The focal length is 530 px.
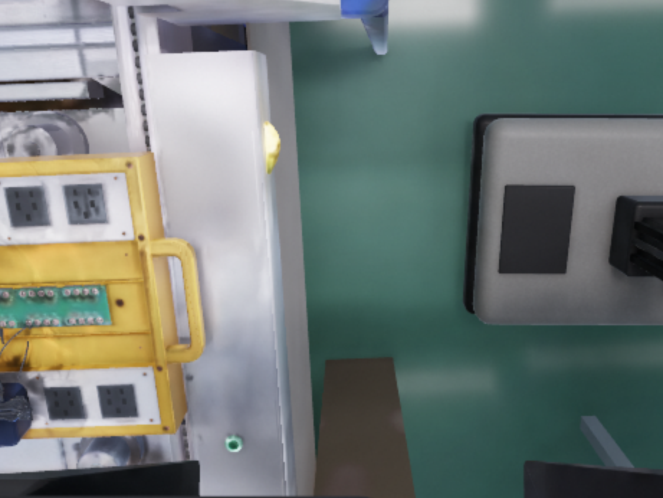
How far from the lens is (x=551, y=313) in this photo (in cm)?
118.8

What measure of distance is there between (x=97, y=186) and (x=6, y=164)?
0.289 feet

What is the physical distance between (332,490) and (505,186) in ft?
2.273

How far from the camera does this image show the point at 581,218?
44.18 inches

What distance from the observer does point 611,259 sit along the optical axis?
3.702 feet

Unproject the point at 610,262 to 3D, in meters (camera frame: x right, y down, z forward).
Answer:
(0.613, 0.028, 1.135)

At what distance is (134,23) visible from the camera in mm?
520

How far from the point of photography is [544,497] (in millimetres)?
132

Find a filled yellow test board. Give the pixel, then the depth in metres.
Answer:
[19, 313], 0.562 metres

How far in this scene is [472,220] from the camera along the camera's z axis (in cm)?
123.1

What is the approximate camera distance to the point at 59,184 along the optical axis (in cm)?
51.5

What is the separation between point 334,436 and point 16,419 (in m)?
0.714

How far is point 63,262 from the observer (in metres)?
0.550

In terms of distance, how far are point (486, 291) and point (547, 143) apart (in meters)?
0.350

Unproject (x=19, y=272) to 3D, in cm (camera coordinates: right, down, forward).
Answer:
(-32.1, 2.3, 55.5)

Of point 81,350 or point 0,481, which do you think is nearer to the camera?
point 0,481

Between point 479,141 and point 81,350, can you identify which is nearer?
point 81,350

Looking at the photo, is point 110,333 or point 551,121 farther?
point 551,121
